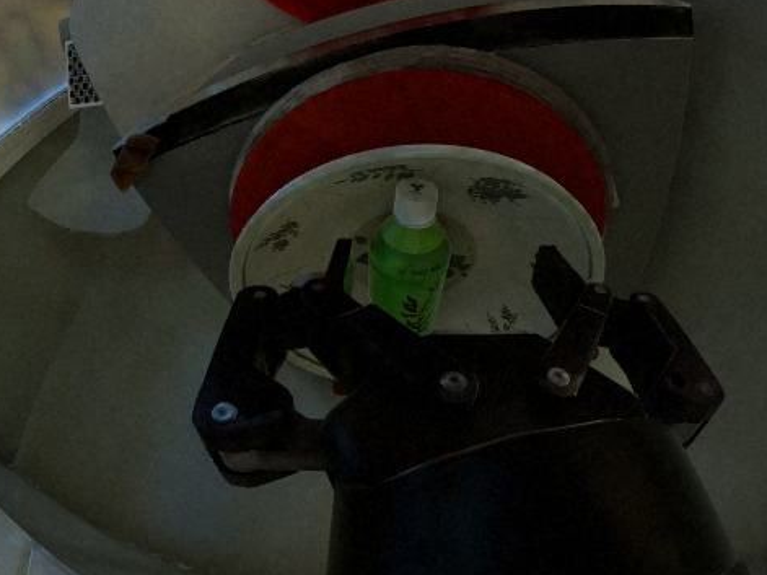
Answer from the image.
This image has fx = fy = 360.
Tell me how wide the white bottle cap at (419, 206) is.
29 millimeters
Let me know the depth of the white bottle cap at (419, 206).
240 millimeters
